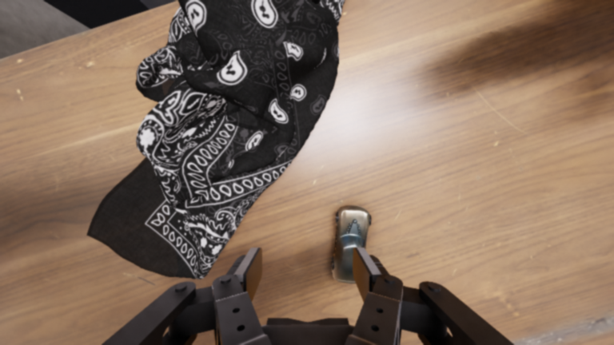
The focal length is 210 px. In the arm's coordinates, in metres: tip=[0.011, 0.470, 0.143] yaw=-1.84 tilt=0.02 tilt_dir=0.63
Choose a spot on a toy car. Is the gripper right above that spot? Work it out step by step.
Toy car: pixel (354, 216)
Going straight down, the gripper lands at: (308, 225)
Offset right in the picture ≈ 0.047 m
Offset up in the picture ≈ 0.014 m
Picture right, in the arm's axes = (cos(yaw), sin(yaw)) = (cos(-1.84), sin(-1.84)) = (-0.266, -0.964)
Picture up, in the arm's axes = (-sin(yaw), cos(yaw)) = (0.964, -0.266)
Move = offset right · picture right + offset up · picture up = 0.047 · (-0.266, -0.964) + 0.014 · (0.964, -0.266) = (0.001, -0.049) m
Goal = tip + move = (0.011, 0.470) + (0.001, -0.049) = (0.012, 0.421) m
Distance to move = √(0.001² + (-0.049)²) = 0.049 m
Lined up (within 0.02 m)? 0.049 ≥ 0.02, so no
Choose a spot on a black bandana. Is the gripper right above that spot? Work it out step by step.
Black bandana: pixel (202, 185)
Going straight down, the gripper lands at: (308, 225)
Offset right in the picture ≈ -0.088 m
Offset up in the picture ≈ 0.051 m
Picture right, in the arm's axes = (cos(yaw), sin(yaw)) = (cos(-1.84), sin(-1.84)) = (-0.266, -0.964)
Picture up, in the arm's axes = (-sin(yaw), cos(yaw)) = (0.964, -0.266)
Move = offset right · picture right + offset up · picture up = -0.088 · (-0.266, -0.964) + 0.051 · (0.964, -0.266) = (0.073, 0.071) m
Goal = tip + move = (0.011, 0.470) + (0.073, 0.071) = (0.084, 0.541) m
Distance to move = √(0.073² + 0.071²) = 0.102 m
Lined up (within 0.02 m)? 0.102 ≥ 0.02, so no
